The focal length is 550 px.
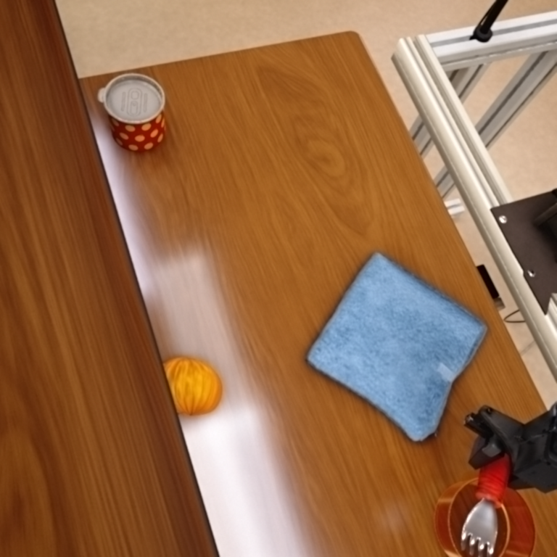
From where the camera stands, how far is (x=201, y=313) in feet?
1.892

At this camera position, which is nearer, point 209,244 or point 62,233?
point 62,233

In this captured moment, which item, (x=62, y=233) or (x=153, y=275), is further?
(x=153, y=275)

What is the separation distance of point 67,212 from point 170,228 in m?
0.141

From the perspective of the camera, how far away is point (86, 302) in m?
0.454

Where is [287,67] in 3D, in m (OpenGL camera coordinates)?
(0.012, 0.270, -0.709)

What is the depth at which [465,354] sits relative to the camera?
23.22 inches

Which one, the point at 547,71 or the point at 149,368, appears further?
the point at 547,71

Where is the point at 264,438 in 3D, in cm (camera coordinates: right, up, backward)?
(-1.4, -15.6, -54.1)

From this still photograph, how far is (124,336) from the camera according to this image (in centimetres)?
44.9

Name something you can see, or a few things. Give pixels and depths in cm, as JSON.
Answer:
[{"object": "red fork", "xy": [493, 485], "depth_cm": 45.7}, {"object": "blue folded towel", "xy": [420, 358], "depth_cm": 58.2}]

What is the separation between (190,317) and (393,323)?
21.4cm

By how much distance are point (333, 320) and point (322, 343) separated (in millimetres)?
28

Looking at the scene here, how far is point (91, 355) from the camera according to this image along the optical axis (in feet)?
1.443

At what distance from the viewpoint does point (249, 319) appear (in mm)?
582

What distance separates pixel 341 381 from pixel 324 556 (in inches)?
6.38

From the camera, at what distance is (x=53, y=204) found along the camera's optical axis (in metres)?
0.480

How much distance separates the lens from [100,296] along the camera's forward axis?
0.458 metres
